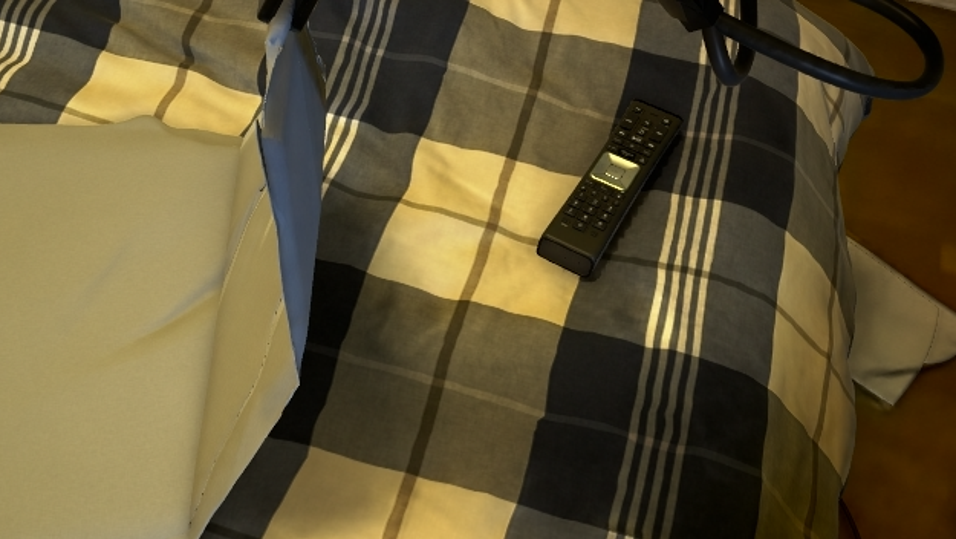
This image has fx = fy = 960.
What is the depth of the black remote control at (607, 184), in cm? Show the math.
Physical span: about 4.5 cm
Endpoints: (586, 171), (633, 200)
Apparent span = sqrt((633 - 586)^2 + (200 - 171)^2) = 55 px
Depth = focal length * physical span / apparent span = 960 * 4.5 / 55 = 78.5 cm
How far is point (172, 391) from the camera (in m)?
0.665
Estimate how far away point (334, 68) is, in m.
0.851
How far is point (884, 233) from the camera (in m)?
1.629
